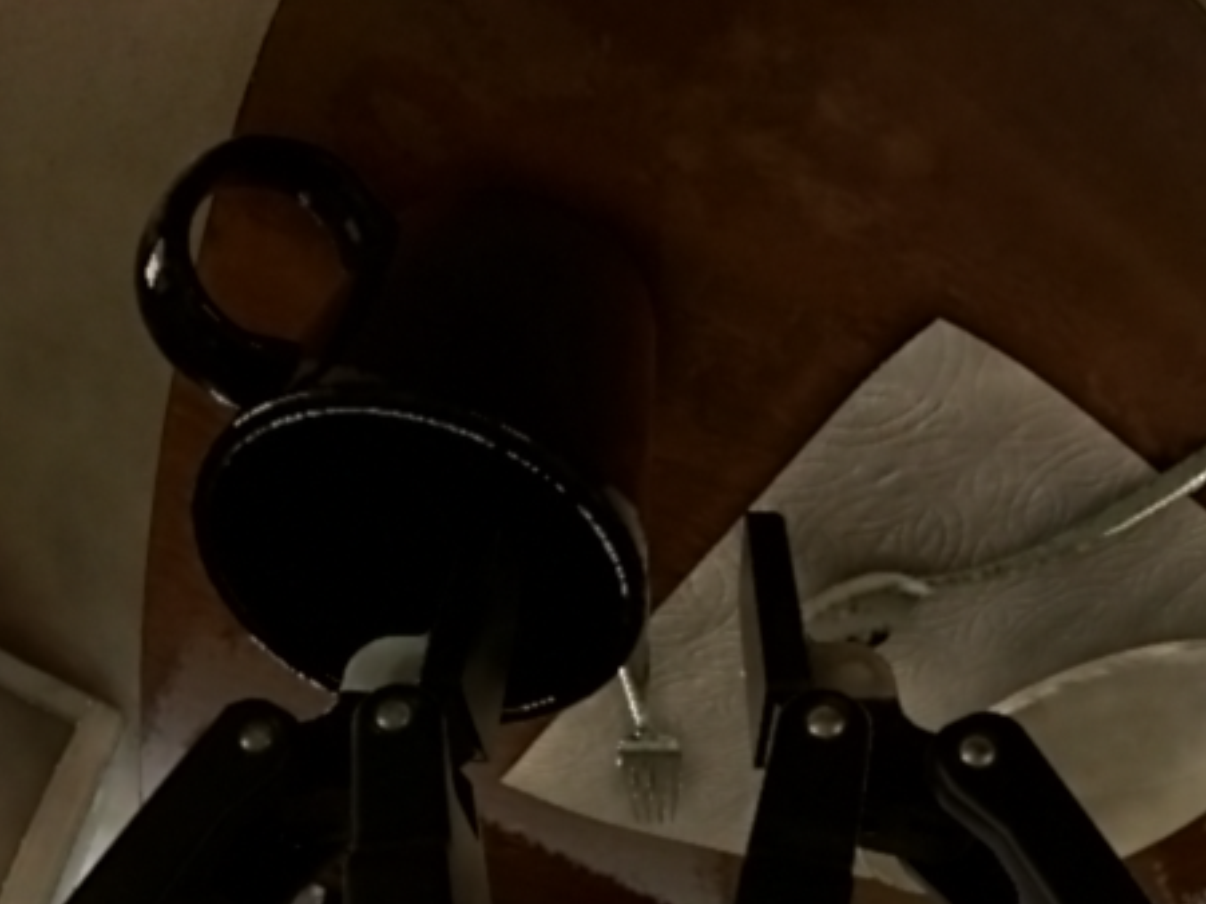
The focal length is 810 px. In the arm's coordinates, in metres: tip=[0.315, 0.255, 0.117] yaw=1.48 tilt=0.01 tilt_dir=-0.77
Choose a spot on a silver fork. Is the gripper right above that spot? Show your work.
Silver fork: pixel (637, 747)
Going straight down, the gripper lands at: (643, 319)
Offset right in the picture ≈ -0.007 m
Offset up in the picture ≈ -0.196 m
Picture right, in the arm's axes = (cos(yaw), sin(yaw)) = (cos(1.48), sin(1.48)) = (0.091, 0.996)
Picture up, in the arm's axes = (-sin(yaw), cos(yaw)) = (-0.996, 0.091)
Move = offset right × picture right + offset up × picture up = -0.007 × (0.091, 0.996) + (-0.196) × (-0.996, 0.091) = (0.195, -0.025) m
New position = tip + move = (0.315, 0.255) + (0.195, -0.025) = (0.510, 0.230) m
Length of the move = √(0.195² + (-0.025)²) = 0.197 m
Lined up (within 0.02 m)? 0.197 ≥ 0.02, so no
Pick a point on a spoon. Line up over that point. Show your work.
Spoon: pixel (840, 616)
Going straight down, the gripper lands at: (643, 319)
Offset right in the picture ≈ 0.064 m
Offset up in the picture ≈ -0.112 m
Picture right, in the arm's axes = (cos(yaw), sin(yaw)) = (cos(1.48), sin(1.48)) = (0.091, 0.996)
Picture up, in the arm's axes = (-sin(yaw), cos(yaw)) = (-0.996, 0.091)
Move = offset right × picture right + offset up × picture up = 0.064 × (0.091, 0.996) + (-0.112) × (-0.996, 0.091) = (0.117, 0.054) m
New position = tip + move = (0.315, 0.255) + (0.117, 0.054) = (0.432, 0.309) m
Length of the move = √(0.117² + 0.054²) = 0.129 m
Lined up to begin with (within 0.02 m)? 0.129 ≥ 0.02, so no
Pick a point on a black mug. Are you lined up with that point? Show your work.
Black mug: pixel (512, 330)
Going straight down, the gripper lands at: (643, 319)
Offset right in the picture ≈ -0.019 m
Offset up in the picture ≈ 0.034 m
Picture right, in the arm's axes = (cos(yaw), sin(yaw)) = (cos(1.48), sin(1.48)) = (0.091, 0.996)
Picture up, in the arm's axes = (-sin(yaw), cos(yaw)) = (-0.996, 0.091)
Move = offset right × picture right + offset up × picture up = -0.019 × (0.091, 0.996) + 0.034 × (-0.996, 0.091) = (-0.036, -0.016) m
New position = tip + move = (0.315, 0.255) + (-0.036, -0.016) = (0.279, 0.239) m
Length of the move = √((-0.036)² + (-0.016)²) = 0.039 m
Lined up (within 0.02 m)? 0.039 ≥ 0.02, so no
